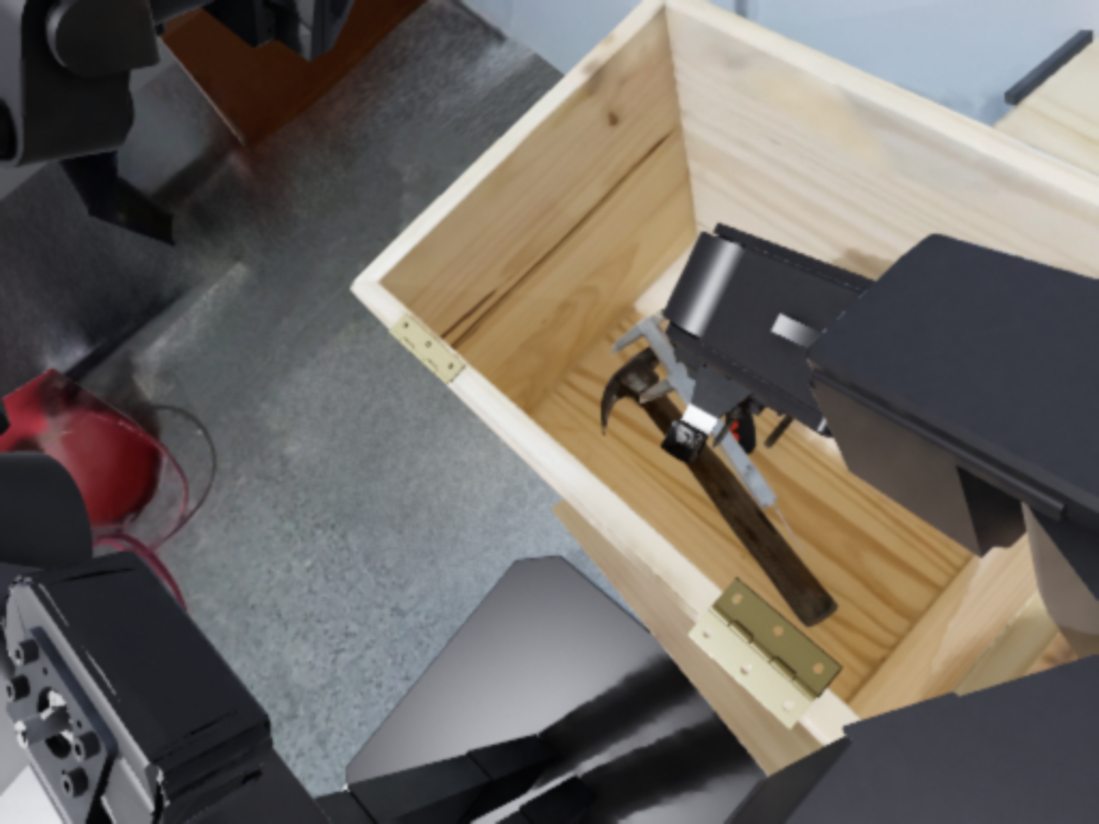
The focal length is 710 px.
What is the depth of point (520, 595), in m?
1.335
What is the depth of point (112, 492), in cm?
167.4
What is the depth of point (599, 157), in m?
0.603
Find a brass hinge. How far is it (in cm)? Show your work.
Pixel: (767, 653)
Opposite edges: (738, 681), (790, 622)
Size in the image = √((790 - 738)² + (681 - 622)²) = 79 px
Physical size ≈ 4.0 cm
Distance = focal length · physical size / size in the image = 710 · 4.0 / 79 = 35.9 cm
